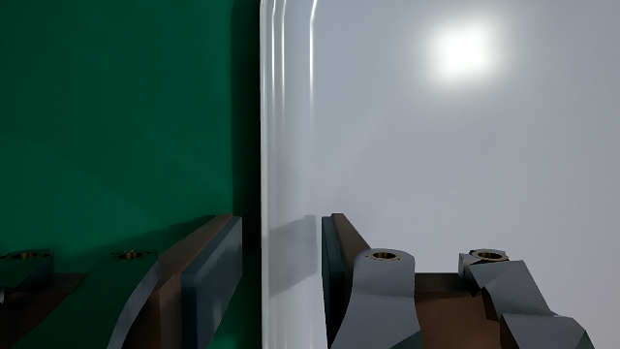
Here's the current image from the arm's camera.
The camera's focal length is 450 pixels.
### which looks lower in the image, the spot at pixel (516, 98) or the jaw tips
In the image, the jaw tips appear lower than the spot at pixel (516, 98).

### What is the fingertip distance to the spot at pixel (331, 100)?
Something like 0.053 meters.

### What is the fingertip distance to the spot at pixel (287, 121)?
Something like 0.041 meters.

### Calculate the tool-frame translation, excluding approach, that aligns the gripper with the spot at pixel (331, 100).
Shift 0.017 meters right and 0.048 meters up.

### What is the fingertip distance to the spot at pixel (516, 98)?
Something like 0.103 meters.

